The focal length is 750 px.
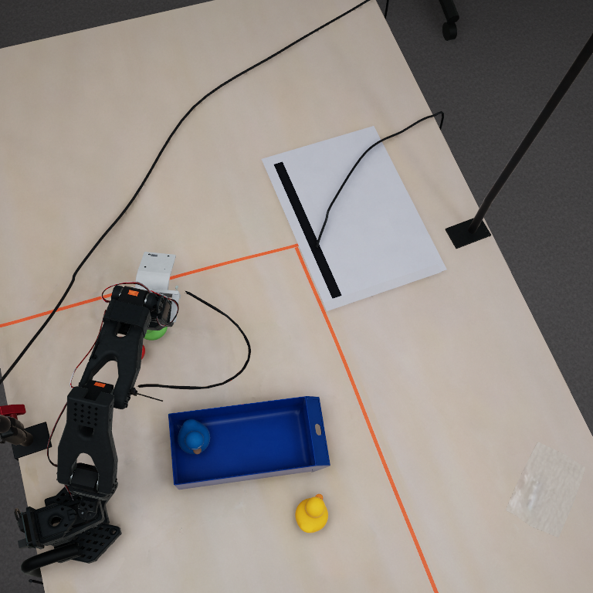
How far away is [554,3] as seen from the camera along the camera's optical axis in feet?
8.045

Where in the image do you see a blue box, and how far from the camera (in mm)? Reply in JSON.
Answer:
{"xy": [289, 429], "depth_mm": 1090}

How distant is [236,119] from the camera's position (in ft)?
4.291

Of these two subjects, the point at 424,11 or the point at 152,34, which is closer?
the point at 152,34

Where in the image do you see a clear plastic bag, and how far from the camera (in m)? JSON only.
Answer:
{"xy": [549, 479], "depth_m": 1.076}

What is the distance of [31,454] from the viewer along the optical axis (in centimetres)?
106.0

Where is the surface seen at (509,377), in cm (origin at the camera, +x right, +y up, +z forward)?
(32.6, -12.4, 114.2)

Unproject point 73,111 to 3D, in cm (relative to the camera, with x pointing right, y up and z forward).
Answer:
(-38.6, 32.0, 129.7)

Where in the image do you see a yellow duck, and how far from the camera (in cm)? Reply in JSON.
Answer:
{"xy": [306, 515], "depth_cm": 102.4}

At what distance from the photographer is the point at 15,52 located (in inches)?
52.80

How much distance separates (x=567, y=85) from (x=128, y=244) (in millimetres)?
687

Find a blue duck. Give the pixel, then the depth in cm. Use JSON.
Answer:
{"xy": [197, 437], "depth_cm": 103.6}

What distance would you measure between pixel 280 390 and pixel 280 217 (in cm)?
29.5

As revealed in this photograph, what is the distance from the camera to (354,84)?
1351 mm

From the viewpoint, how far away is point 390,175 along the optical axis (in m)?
1.275

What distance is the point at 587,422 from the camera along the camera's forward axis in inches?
74.36

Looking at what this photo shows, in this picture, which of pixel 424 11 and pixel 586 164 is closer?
pixel 586 164

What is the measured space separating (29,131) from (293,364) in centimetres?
60.9

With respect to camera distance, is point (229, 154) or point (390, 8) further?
point (390, 8)

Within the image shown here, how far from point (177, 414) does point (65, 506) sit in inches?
7.42

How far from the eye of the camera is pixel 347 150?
129.0 cm
